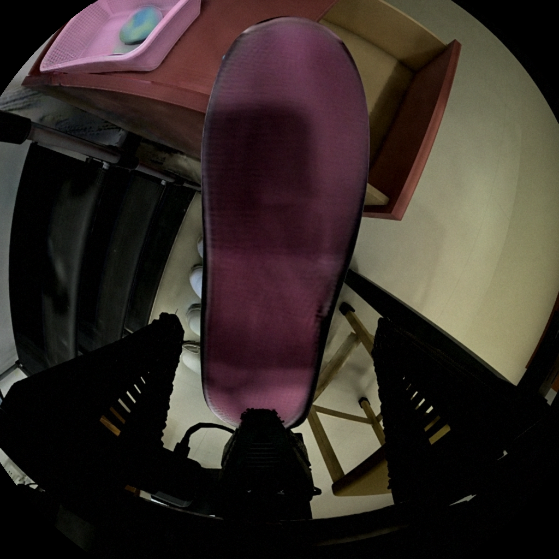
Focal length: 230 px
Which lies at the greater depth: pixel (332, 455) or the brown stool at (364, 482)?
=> pixel (332, 455)
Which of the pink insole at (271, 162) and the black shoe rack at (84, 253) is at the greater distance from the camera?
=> black shoe rack
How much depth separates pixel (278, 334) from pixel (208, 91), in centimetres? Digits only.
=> 6.6
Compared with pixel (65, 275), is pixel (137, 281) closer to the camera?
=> No
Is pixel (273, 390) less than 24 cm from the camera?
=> Yes
